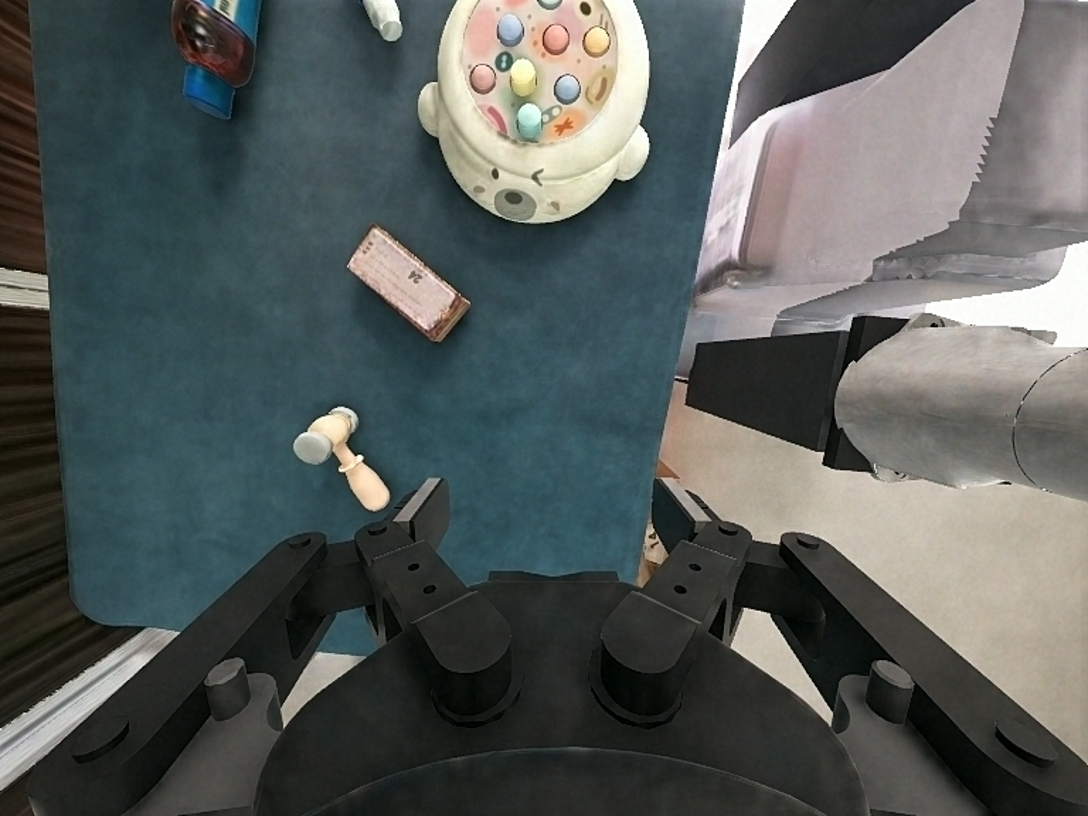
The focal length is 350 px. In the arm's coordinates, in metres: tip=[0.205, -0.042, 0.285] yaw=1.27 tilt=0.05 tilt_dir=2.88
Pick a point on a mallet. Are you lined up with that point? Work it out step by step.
Mallet: pixel (363, 478)
Spot straight below the gripper: (548, 407)
Gap right in the picture: about -0.202 m
Gap up in the picture: about -0.073 m
Picture right, in the arm's axes = (cos(yaw), sin(yaw)) = (cos(1.27), sin(1.27)) = (0.296, 0.955)
Picture up, in the arm's axes = (-sin(yaw), cos(yaw)) = (-0.955, 0.296)
Move = gap right * picture right + gap up * picture up = -0.202 * (0.296, 0.955) + (-0.073) * (-0.955, 0.296) = (0.010, -0.215) m
Goal = tip + move = (0.205, -0.042) + (0.010, -0.215) = (0.215, -0.257) m
Distance to move = sqrt(0.010^2 + (-0.215)^2) = 0.215 m
Lined up (within 0.02 m)? 0.215 >= 0.02, so no
